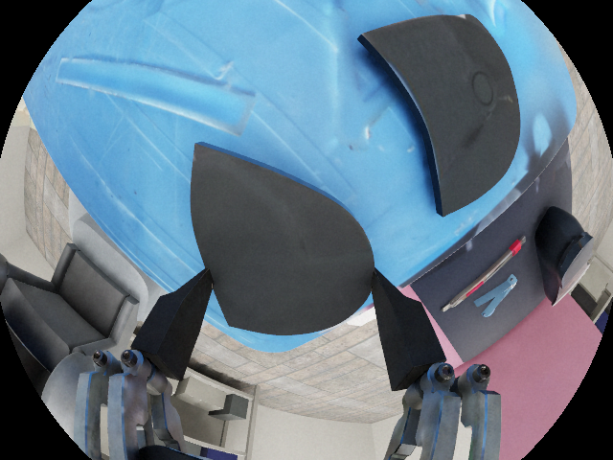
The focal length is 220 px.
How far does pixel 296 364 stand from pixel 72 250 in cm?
111.7

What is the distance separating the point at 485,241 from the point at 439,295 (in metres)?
0.077

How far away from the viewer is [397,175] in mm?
104

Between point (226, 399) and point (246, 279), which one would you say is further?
point (226, 399)

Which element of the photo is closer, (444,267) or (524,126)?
(524,126)

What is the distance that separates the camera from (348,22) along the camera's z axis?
2.69 inches

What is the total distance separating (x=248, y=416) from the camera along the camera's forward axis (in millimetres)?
1283

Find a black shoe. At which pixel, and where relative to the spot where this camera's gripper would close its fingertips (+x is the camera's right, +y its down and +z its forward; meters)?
[551, 253], offset (0.284, 0.009, 0.020)

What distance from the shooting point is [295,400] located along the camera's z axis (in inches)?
52.36

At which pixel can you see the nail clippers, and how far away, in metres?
(494, 292), 0.197 metres

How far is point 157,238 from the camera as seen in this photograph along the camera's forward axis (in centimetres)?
12.2

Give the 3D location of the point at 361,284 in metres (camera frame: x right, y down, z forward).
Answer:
(0.027, 0.026, 0.101)

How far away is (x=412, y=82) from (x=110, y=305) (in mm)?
518

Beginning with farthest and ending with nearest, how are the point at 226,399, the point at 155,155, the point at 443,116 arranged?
1. the point at 226,399
2. the point at 155,155
3. the point at 443,116

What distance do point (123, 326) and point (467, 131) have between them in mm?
530

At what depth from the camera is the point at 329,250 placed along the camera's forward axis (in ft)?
0.300

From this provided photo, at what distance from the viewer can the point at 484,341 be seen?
0.268m

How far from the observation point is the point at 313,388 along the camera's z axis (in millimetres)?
1201

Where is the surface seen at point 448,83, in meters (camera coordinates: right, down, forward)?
(0.067, -0.068, 0.070)
